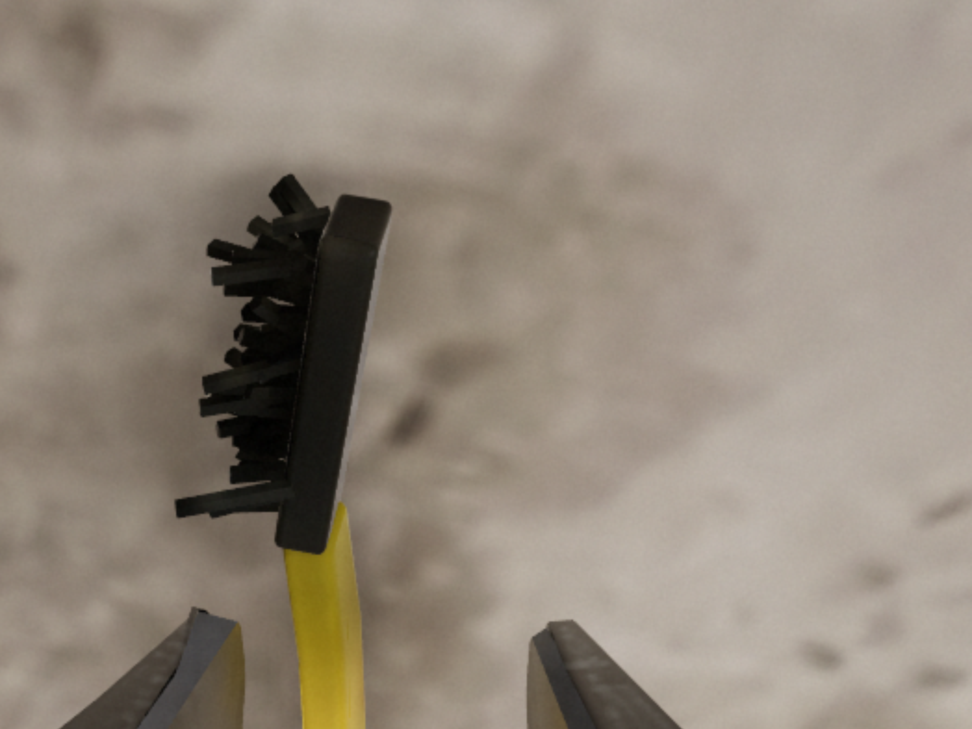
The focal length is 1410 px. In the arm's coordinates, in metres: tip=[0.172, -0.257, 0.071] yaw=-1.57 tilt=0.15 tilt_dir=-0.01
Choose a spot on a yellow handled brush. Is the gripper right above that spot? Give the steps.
Yellow handled brush: pixel (301, 342)
Spot straight below the gripper: (380, 520)
Gap right in the picture ≈ -0.007 m
Gap up in the picture ≈ 0.031 m
Picture right, in the arm's axes = (cos(yaw), sin(yaw)) = (cos(-1.57), sin(-1.57)) = (0.001, -1.000)
Picture up, in the arm's axes = (-sin(yaw), cos(yaw)) = (1.000, 0.001)
Move = gap right * picture right + gap up * picture up = -0.007 * (0.001, -1.000) + 0.031 * (1.000, 0.001) = (0.031, 0.007) m
Goal = tip + move = (0.172, -0.257) + (0.031, 0.007) = (0.203, -0.250) m
Length of the move = sqrt(0.031^2 + 0.007^2) = 0.032 m
Lined up (within 0.02 m)? 0.032 >= 0.02, so no
